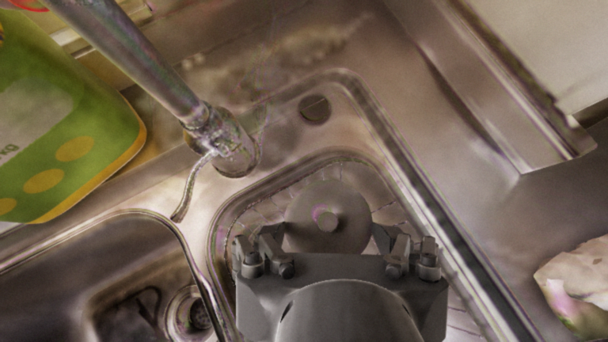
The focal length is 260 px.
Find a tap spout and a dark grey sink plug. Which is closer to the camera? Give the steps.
Tap spout: at (209, 130), depth ≈ 19.2 cm
Dark grey sink plug: at (342, 210), depth ≈ 22.4 cm
Depths: 19.2 < 22.4
Answer: tap spout
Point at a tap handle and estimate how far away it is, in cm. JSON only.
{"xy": [186, 198], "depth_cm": 20.4}
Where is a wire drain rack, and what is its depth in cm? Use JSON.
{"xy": [310, 173], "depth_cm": 28.2}
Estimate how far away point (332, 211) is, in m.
0.224
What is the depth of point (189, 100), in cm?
16.2
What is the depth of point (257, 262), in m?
0.114
